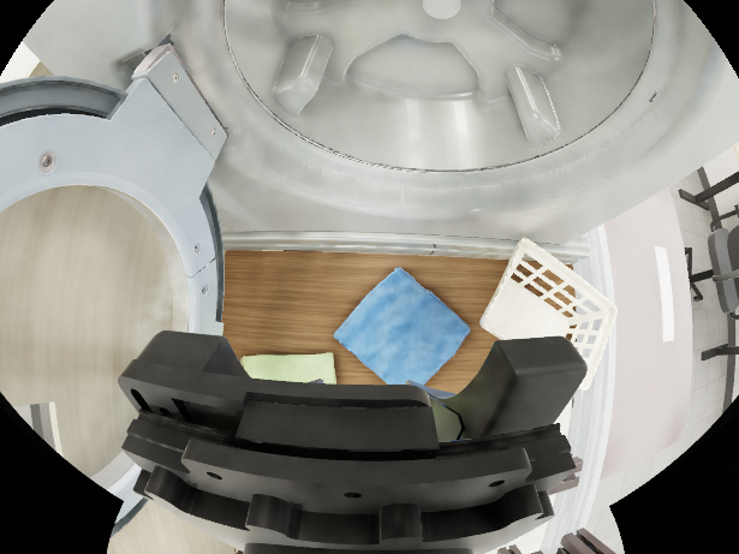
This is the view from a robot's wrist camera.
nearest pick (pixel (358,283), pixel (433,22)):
pixel (433,22)
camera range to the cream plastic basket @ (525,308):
301 millimeters
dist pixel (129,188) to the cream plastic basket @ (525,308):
360 millimeters
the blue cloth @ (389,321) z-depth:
293 millimeters
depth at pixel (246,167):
166 millimeters
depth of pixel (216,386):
40 millimeters
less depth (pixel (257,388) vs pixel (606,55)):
pixel (257,388)
